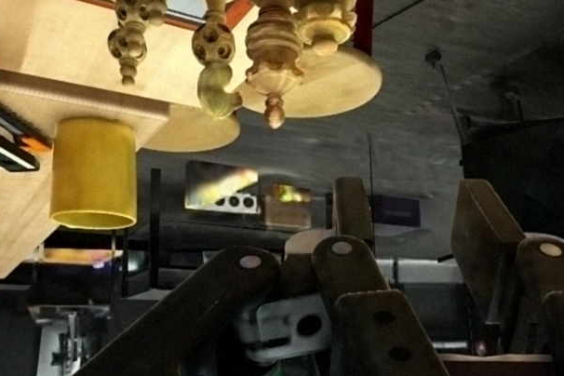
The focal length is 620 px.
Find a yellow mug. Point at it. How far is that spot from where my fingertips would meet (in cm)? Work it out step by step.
Where the fingertips would meet: at (407, 211), depth ~ 17.0 cm
Yellow mug: at (106, 165), depth ~ 62.8 cm
Ahead = object depth - fingertip depth = 62.8 - 17.0 = 45.8 cm
Right of the fingertips ~ -22.5 cm
Down from the fingertips ~ -8.3 cm
Total distance = sqrt(ahead**2 + right**2 + down**2) = sqrt(45.8**2 + (-22.5)**2 + (-8.3)**2) = 51.7 cm
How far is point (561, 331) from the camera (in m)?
0.095
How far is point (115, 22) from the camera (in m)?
0.462
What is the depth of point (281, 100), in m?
0.280
